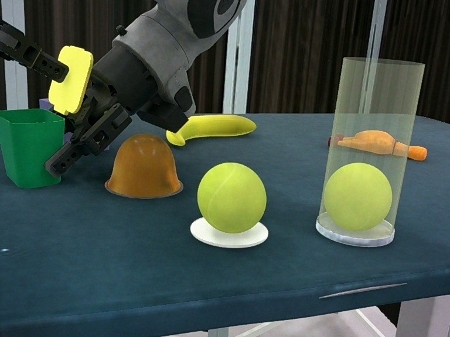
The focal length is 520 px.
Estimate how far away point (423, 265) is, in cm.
44.5
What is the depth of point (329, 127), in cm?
101.0
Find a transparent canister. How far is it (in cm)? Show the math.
Position in the image: (355, 151)
Edge pixels: (353, 245), (384, 59)
Size in pixels = sqrt((384 - 353)**2 + (245 - 59)**2) = 189 px
True size ~ 16.7 cm
Distance = focal length * true size / size in pixels = 520 * 16.7 / 189 = 45.9 cm
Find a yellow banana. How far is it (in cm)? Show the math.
Position in the image: (215, 125)
Edge pixels: (208, 115), (212, 136)
Size in pixels = sqrt((212 - 208)**2 + (136 - 115)**2) = 21 px
True size ~ 3.5 cm
Distance = focal length * true size / size in pixels = 520 * 3.5 / 21 = 86.7 cm
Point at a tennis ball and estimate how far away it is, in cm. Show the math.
Position in the image: (237, 204)
Edge pixels: (232, 162), (232, 233)
Size in pixels = 233 - 162 = 71 px
True size ~ 6.3 cm
Distance = focal length * true size / size in pixels = 520 * 6.3 / 71 = 46.1 cm
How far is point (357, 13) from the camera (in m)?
1.443
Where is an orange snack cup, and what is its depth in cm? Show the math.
Position in the image: (153, 160)
Edge pixels: (144, 134), (144, 198)
Size in pixels = 198 - 134 = 64 px
True size ~ 7.4 cm
Distance = focal length * true size / size in pixels = 520 * 7.4 / 64 = 60.1 cm
